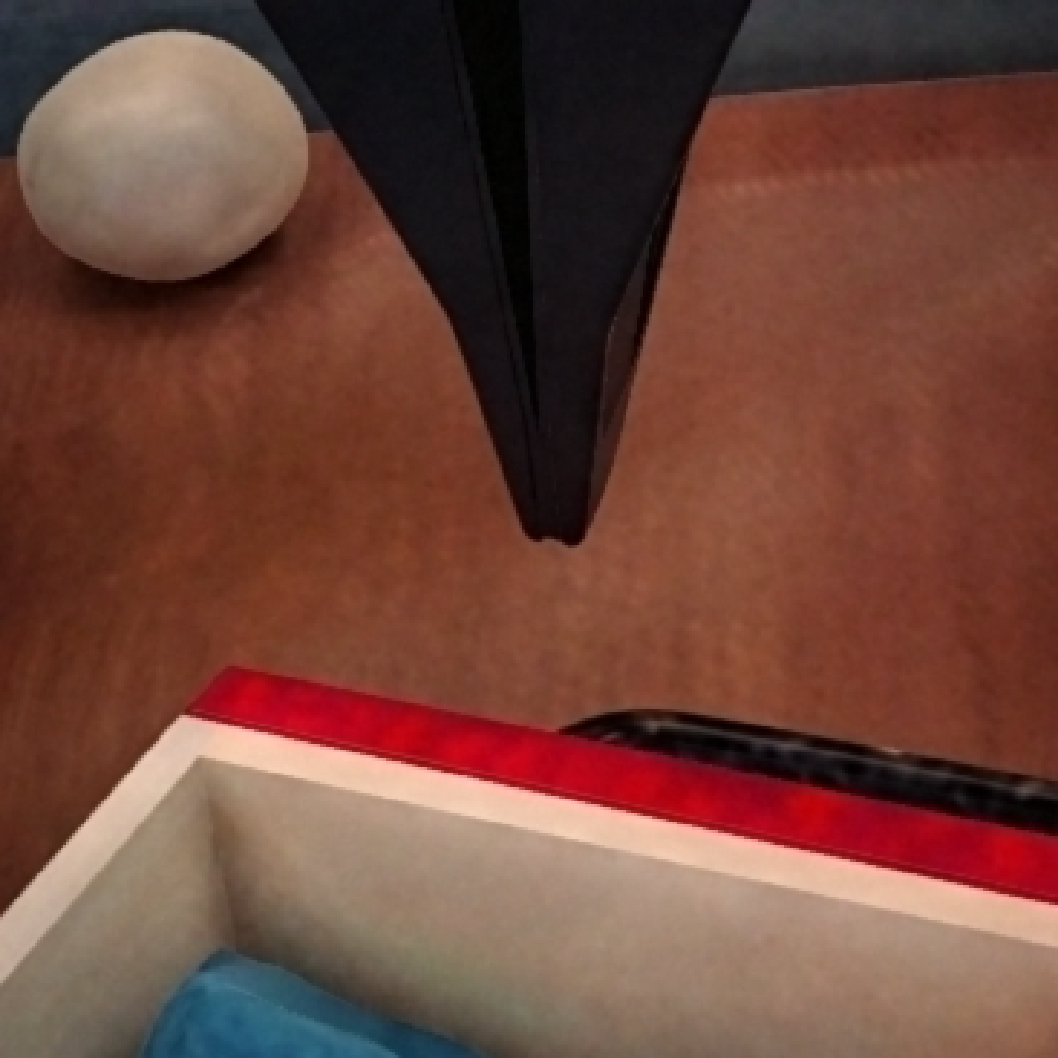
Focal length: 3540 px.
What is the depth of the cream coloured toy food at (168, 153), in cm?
62.0
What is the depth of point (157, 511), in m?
0.550
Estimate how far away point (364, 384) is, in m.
0.577
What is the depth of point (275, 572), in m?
0.533
